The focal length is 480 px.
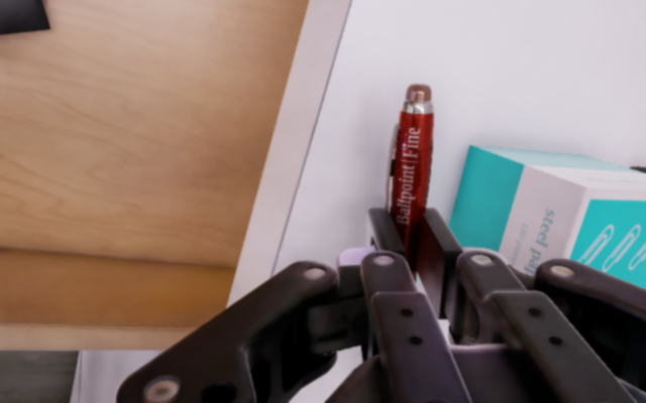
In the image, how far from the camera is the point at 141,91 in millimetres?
288

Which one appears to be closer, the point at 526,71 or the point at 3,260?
the point at 526,71

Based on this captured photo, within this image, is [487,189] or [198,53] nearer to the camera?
[487,189]

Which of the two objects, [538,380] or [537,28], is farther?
[537,28]

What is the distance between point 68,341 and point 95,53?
0.514 feet

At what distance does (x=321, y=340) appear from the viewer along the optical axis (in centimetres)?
11.8

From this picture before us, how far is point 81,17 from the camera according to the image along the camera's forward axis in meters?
0.263

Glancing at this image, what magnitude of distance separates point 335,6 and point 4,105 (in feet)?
0.664

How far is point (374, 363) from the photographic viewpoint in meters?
0.091

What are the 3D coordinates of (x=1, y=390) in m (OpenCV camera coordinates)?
(-0.697, 0.410, 1.041)

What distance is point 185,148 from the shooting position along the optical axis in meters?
0.310

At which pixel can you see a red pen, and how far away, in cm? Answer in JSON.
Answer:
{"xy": [415, 160], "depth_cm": 14.9}

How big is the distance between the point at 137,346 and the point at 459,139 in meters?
0.193

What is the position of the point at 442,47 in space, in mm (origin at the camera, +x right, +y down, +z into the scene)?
(44, -57, 178)

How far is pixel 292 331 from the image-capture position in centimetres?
12.8

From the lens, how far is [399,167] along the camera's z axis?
152 mm

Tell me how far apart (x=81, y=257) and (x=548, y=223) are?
271mm

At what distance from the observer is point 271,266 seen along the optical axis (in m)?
0.185
